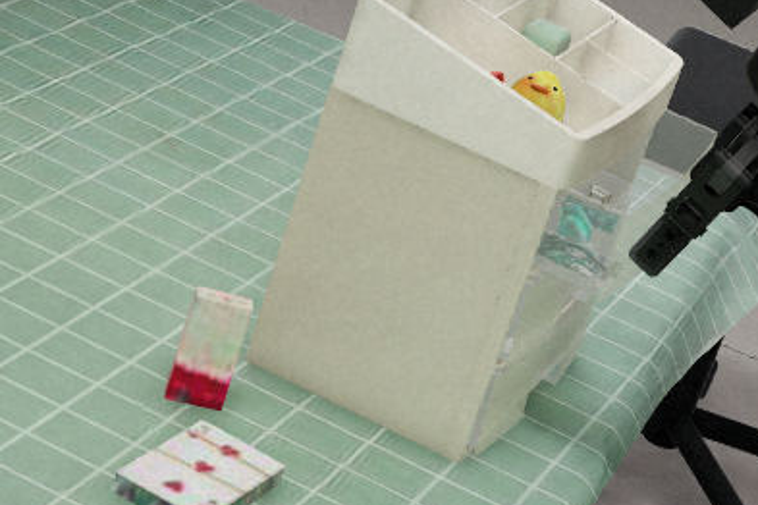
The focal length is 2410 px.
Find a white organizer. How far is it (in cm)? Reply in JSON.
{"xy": [488, 268], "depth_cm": 140.0}
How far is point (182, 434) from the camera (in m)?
1.346
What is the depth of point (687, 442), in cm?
295.7
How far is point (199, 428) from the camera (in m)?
1.358
